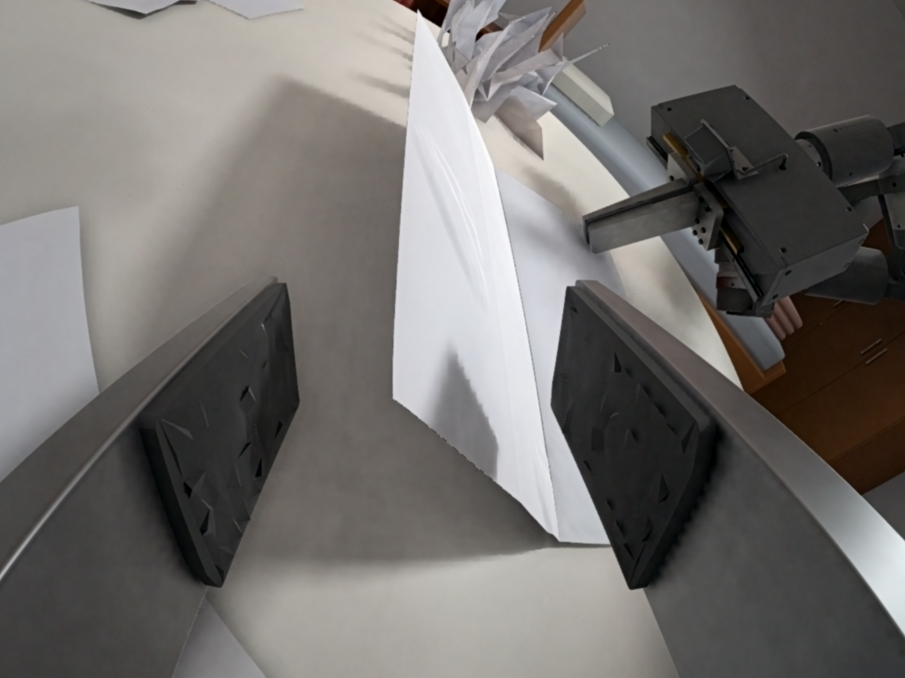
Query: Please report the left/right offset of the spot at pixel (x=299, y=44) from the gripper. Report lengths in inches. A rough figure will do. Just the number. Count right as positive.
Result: -3
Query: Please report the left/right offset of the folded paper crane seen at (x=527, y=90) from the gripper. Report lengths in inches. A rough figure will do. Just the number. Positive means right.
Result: 3
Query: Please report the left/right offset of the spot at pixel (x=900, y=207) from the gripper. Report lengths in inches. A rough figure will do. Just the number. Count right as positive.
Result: 15
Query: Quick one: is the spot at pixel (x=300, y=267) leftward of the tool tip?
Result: yes
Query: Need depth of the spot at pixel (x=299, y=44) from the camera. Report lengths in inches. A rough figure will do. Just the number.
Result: 9
